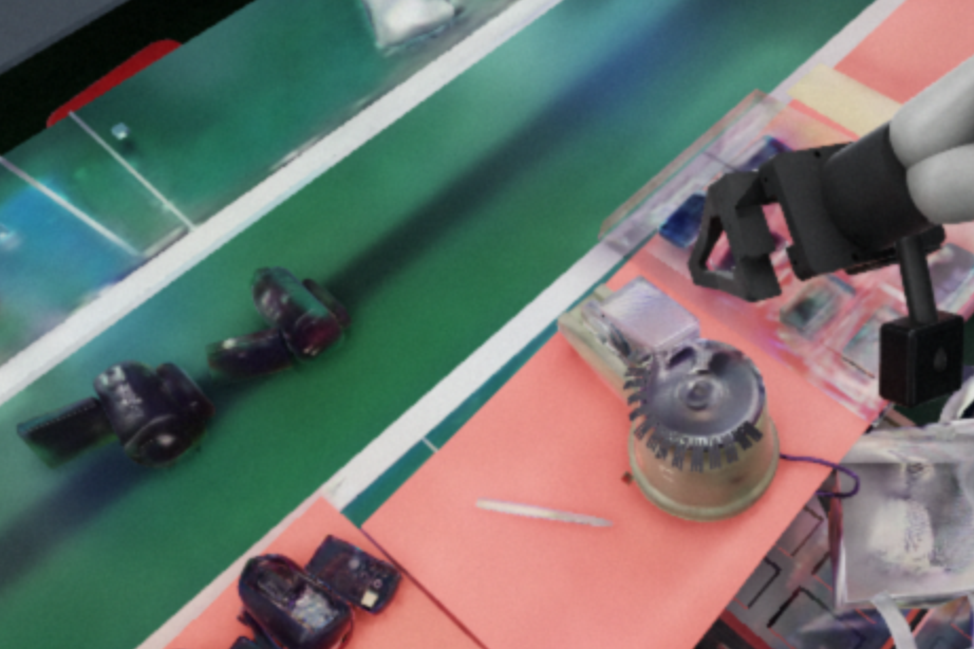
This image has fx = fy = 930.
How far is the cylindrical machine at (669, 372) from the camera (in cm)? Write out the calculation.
True span ≈ 23.3 cm
Endpoints: (625, 283), (741, 513)
Apparent span = sqrt((741 - 625)^2 + (513 - 283)^2) = 258 px
Distance = focal length * true span / apparent span = 930 * 23.3 / 258 = 84.0 cm
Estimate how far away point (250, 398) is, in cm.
99.5
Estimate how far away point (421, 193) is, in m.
1.15
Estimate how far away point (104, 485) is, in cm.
95.1
